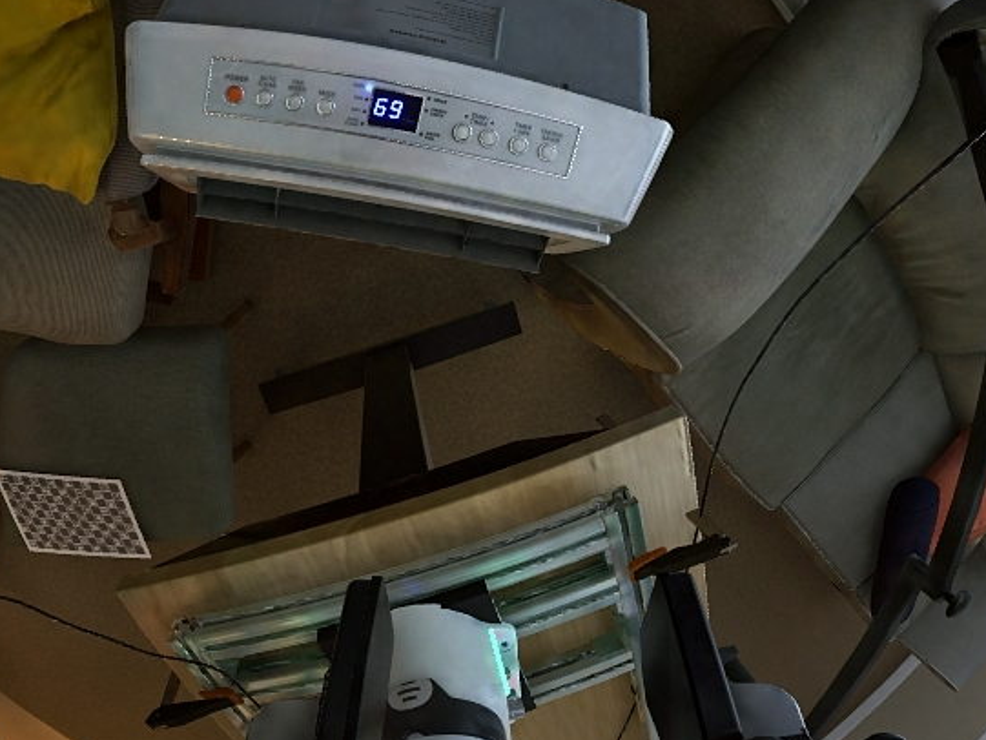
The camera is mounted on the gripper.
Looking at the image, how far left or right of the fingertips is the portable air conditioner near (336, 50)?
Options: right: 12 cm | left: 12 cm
left: 12 cm
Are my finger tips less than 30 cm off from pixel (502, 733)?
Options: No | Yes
No
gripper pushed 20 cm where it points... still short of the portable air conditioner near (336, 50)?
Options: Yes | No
Yes
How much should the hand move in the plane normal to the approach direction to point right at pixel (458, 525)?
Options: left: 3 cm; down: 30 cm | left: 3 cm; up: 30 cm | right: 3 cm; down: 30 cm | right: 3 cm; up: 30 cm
left: 3 cm; down: 30 cm
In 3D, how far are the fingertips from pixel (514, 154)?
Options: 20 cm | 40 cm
40 cm
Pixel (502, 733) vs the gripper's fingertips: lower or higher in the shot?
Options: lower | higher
lower
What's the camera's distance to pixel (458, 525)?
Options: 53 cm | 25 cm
53 cm
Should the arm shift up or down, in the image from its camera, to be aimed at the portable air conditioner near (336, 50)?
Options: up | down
up
